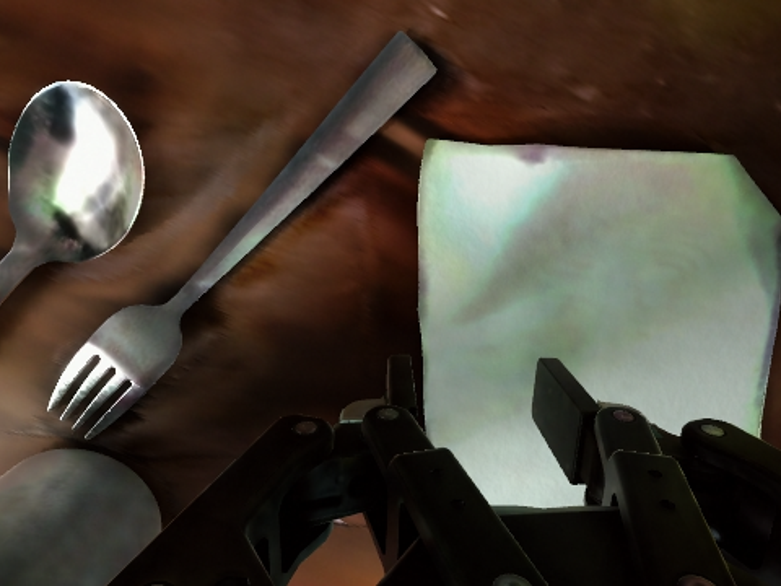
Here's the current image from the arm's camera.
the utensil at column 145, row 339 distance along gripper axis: 0.028 m
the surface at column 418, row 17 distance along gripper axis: 0.045 m
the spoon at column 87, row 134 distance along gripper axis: 0.027 m
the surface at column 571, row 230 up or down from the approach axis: up
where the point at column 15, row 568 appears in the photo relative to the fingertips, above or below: below
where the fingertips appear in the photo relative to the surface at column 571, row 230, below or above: below
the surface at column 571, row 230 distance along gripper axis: 0.038 m
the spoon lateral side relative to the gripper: left
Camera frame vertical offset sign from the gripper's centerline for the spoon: up
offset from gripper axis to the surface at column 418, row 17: left by 0.013 m and up by 0.116 m
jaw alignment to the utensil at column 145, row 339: left by 0.112 m and up by 0.007 m
